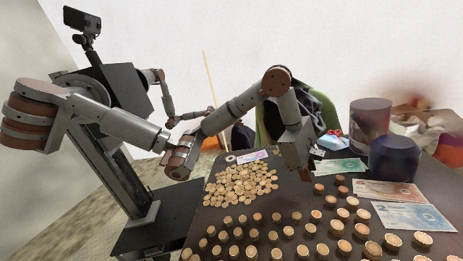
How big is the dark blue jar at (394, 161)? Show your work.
Physical size ~ 14.2 cm
Edges: (392, 181), (397, 134)
Size in the image = sqrt((397 - 392)**2 + (181 - 134)**2) = 47 px
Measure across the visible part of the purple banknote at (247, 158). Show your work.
Physical size ~ 14.5 cm
Edges: (237, 161), (266, 153)
Size in the image = sqrt((266 - 237)**2 + (161 - 153)**2) = 30 px
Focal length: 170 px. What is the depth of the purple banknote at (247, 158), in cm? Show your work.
Distance = focal length * physical size / size in the image = 170 * 14.5 / 30 = 82.2 cm
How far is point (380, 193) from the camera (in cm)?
48.7
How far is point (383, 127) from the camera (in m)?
0.567
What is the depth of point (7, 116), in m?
0.362
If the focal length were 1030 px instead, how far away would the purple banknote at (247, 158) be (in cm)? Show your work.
Distance = focal length * physical size / size in the image = 1030 * 14.5 / 30 = 497.8 cm
